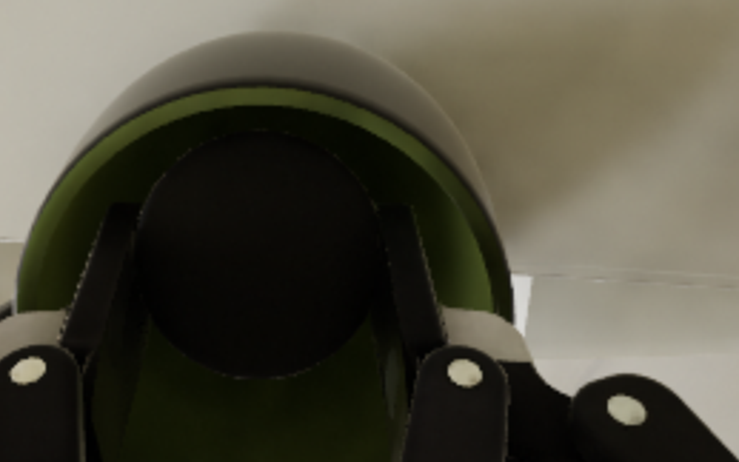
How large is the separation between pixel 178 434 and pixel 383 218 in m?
0.08

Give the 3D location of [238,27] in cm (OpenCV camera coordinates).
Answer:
(-4.1, -6.4, 21.9)

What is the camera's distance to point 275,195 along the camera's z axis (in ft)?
0.40

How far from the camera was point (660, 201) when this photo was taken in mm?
248

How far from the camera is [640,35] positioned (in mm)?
232

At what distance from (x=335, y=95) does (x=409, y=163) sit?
0.10 m

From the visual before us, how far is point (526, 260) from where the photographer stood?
0.25 metres

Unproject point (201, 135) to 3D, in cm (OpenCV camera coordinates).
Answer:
(-5.3, -3.0, 22.0)

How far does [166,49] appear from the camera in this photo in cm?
21.9

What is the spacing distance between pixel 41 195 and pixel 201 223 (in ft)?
0.44

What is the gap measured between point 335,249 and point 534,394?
0.131ft

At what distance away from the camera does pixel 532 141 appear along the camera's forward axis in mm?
239

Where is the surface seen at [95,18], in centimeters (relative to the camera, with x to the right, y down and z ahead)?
(-8.5, -6.6, 21.4)

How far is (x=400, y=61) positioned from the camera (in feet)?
0.74

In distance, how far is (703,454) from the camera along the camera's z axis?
8.8 cm

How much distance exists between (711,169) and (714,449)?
17.9 cm

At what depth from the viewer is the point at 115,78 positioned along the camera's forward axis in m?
0.22
